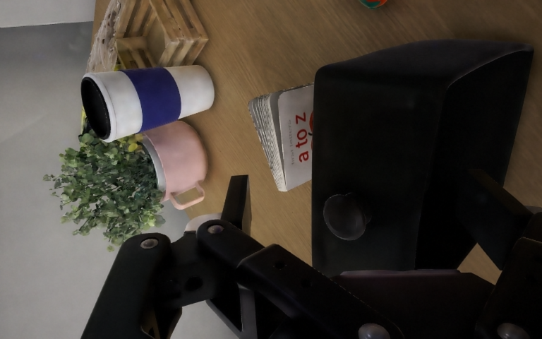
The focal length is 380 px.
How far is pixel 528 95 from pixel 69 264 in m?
0.687

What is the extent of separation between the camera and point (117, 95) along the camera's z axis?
1.512 ft

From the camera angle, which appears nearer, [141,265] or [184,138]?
[141,265]

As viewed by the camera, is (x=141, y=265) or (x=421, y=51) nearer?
(x=141, y=265)

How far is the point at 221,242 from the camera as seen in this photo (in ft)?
0.352

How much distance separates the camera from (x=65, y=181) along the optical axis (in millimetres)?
548

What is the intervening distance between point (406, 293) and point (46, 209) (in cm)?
73.7

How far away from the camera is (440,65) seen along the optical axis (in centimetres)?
17.9

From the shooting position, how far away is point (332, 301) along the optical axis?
0.080 m

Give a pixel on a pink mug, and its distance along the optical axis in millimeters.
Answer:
[178, 159], 584 millimeters

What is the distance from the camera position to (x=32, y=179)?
70.1 centimetres

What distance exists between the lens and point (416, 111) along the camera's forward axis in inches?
6.56

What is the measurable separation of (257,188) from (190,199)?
220 millimetres

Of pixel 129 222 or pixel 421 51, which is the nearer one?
pixel 421 51

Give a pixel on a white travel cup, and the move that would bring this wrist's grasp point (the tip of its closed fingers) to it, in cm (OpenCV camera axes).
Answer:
(126,105), offset (-21.1, -8.2, 29.8)

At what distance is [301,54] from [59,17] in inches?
22.92

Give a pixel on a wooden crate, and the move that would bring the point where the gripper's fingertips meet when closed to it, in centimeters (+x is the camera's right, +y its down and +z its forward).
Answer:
(177, 37), offset (-15.8, -17.9, 33.6)

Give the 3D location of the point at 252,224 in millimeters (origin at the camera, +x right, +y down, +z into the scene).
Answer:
(-29, 87, 600)

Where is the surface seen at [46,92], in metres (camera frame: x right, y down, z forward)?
(-0.471, -0.161, 0.805)

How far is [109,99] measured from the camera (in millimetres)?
453

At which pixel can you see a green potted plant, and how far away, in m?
(142,150), 0.552 m
